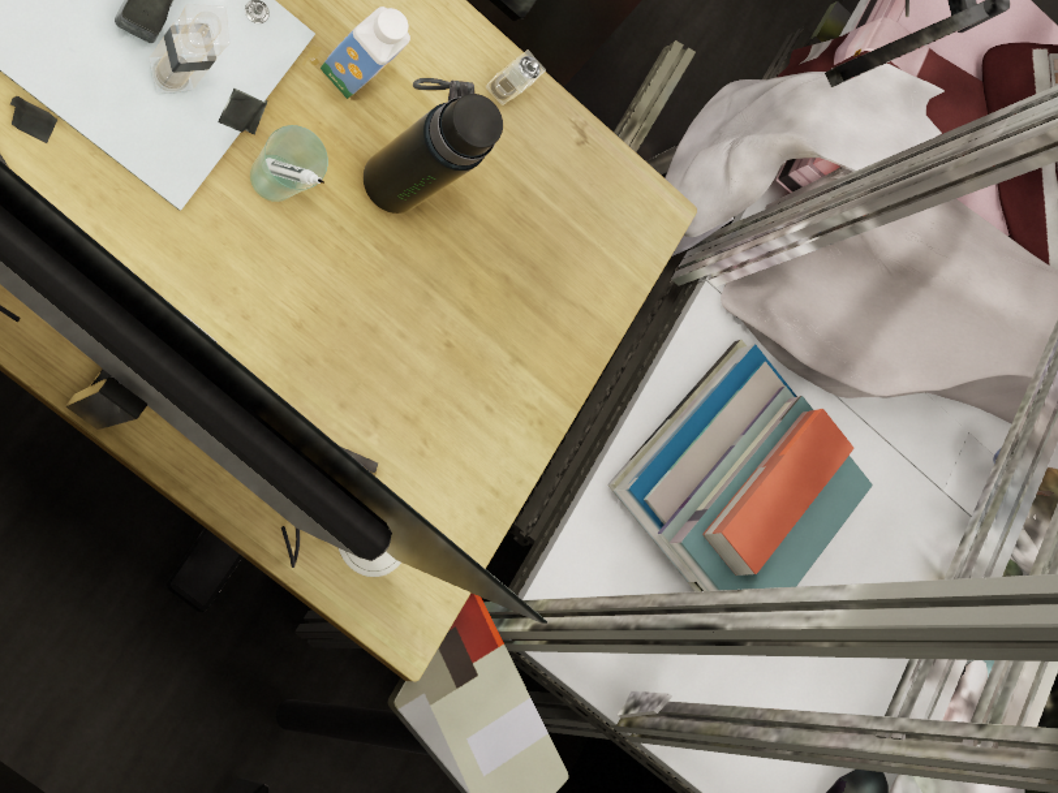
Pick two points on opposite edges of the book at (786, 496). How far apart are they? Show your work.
Real size ≈ 8.0 cm
Edges: (754, 471), (805, 512)
Size in pixels = sqrt((805 - 754)^2 + (512 - 471)^2) = 65 px
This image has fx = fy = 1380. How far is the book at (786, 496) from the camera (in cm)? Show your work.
Depth = focal length * real size / size in pixels = 1380 * 8.0 / 65 = 169.8 cm
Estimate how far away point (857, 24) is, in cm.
212.6
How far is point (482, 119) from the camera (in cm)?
152.0
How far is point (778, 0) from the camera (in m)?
3.098
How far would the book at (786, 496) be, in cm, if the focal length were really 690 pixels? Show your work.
Depth = focal length * real size / size in pixels = 690 * 8.0 / 65 = 84.9 cm
